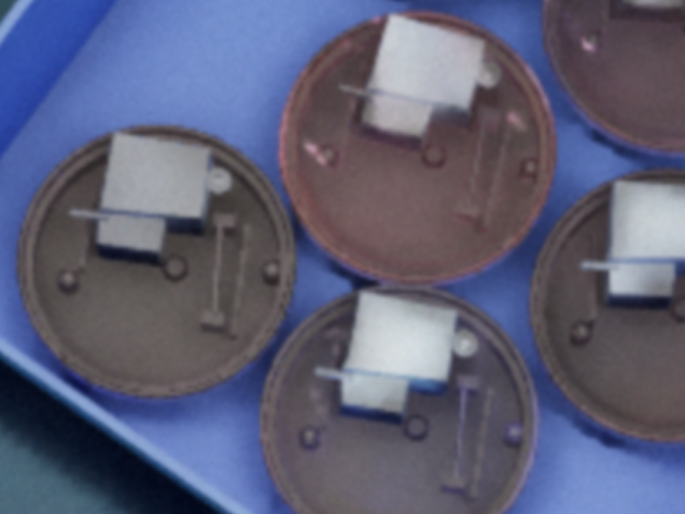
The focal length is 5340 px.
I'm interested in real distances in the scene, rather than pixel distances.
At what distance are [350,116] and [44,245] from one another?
77 millimetres

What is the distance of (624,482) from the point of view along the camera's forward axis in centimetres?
123.4

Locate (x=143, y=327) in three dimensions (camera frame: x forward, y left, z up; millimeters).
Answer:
(1234, 46, -16)

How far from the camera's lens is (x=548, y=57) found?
4.058 ft

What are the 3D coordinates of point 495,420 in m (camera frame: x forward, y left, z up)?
(1.230, -0.035, -0.038)

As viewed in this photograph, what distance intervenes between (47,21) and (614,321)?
0.148m

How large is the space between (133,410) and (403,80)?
9.9cm

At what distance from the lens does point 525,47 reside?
1254 millimetres

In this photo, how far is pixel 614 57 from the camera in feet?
4.090

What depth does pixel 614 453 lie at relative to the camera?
4.053 feet

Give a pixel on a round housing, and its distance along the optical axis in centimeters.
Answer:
(637, 324), 123.4 centimeters

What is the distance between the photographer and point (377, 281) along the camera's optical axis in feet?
4.079

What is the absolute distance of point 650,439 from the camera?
1.218m

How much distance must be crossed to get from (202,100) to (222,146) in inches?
0.94

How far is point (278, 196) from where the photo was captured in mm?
1229
